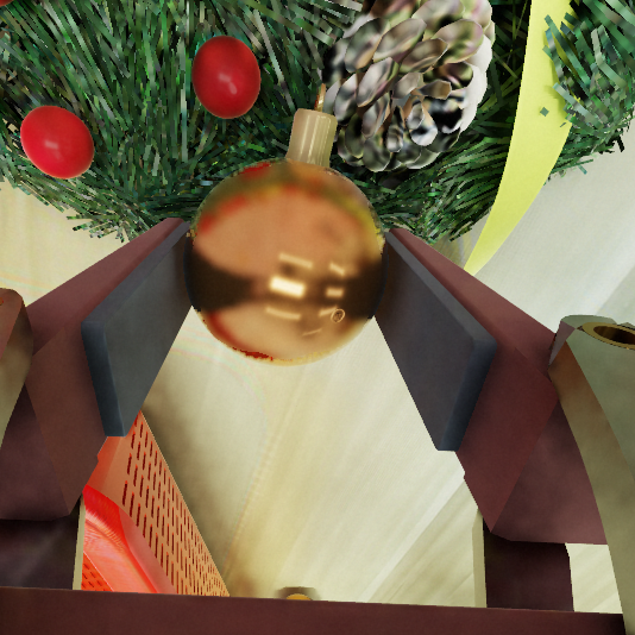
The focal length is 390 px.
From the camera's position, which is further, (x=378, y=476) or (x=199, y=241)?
(x=378, y=476)

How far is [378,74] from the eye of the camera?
0.303 ft

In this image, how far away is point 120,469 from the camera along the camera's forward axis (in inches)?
6.06

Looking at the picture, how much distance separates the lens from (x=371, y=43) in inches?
3.72

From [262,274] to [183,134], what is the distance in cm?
5.2

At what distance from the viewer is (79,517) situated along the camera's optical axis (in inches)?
1.74

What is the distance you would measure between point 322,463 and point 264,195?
208mm

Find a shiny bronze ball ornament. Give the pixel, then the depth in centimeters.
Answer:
(285,281), 7.3 centimeters

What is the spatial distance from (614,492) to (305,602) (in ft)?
0.068

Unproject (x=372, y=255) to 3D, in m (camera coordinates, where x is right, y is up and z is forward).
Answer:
(0.010, 0.012, 0.082)

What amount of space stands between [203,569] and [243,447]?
3.58 inches

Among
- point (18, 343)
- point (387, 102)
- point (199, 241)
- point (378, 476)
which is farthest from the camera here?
point (378, 476)

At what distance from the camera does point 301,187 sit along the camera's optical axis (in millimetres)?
77

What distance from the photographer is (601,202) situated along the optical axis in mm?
188

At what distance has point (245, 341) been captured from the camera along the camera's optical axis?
8.1 cm

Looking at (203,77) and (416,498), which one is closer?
(203,77)

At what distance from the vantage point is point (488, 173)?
0.436 feet

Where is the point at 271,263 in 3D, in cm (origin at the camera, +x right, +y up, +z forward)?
(-0.9, 1.0, 7.3)
